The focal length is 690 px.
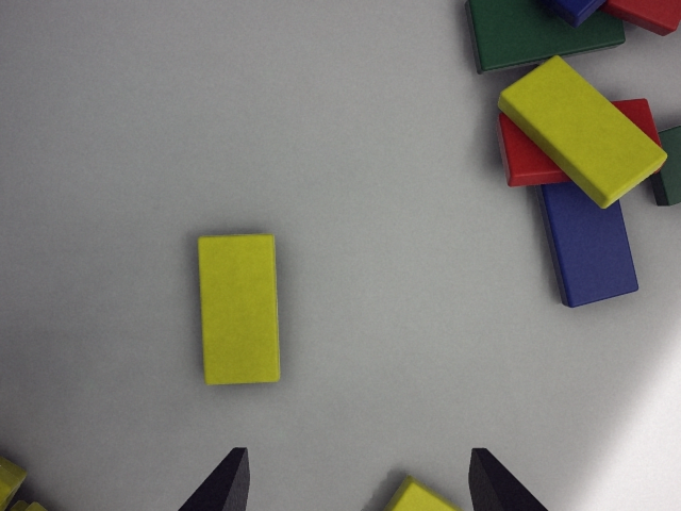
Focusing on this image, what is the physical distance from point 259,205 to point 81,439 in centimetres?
8.6

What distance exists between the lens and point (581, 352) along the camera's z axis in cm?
20.7

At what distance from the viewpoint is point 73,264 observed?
0.198 metres

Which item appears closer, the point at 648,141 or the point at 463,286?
the point at 648,141

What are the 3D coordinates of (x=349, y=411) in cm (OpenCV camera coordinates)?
(0.3, 4.6, 20.4)

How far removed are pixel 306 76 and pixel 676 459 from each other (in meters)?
0.161

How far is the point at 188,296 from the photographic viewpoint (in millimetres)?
200

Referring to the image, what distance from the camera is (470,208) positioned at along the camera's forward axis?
0.664 feet

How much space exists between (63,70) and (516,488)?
0.531 feet

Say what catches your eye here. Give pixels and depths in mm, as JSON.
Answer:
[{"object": "red domino brick", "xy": [531, 161], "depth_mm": 188}, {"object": "yellow domino brick", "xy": [234, 359], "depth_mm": 194}]

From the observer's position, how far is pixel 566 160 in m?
0.180

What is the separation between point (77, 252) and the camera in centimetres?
19.8

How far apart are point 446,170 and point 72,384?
126 mm

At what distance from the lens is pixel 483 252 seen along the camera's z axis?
20.3 cm

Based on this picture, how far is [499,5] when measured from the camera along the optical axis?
0.628 feet

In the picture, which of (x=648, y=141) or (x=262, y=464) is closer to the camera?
(x=648, y=141)

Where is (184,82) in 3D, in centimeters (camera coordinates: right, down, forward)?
(-4.5, -4.9, 19.6)
